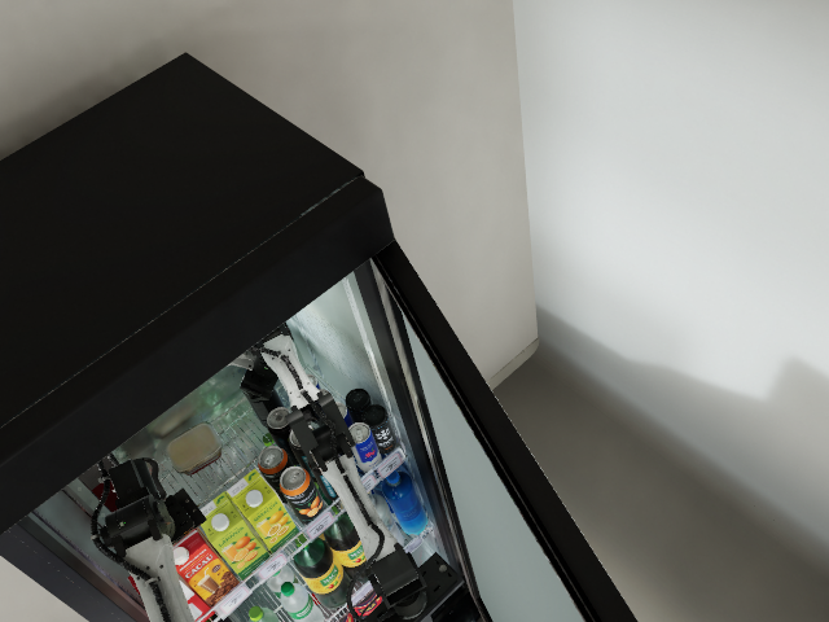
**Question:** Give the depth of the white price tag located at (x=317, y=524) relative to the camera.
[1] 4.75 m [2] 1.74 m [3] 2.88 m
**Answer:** [2]

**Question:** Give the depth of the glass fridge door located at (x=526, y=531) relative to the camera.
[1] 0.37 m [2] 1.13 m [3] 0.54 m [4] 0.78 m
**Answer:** [2]

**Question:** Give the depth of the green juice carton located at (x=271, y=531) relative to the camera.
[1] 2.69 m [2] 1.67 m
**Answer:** [2]

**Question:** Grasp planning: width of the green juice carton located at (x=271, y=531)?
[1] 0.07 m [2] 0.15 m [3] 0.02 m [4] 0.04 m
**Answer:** [1]

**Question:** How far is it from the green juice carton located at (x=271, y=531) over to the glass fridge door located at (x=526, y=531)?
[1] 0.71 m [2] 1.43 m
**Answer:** [1]

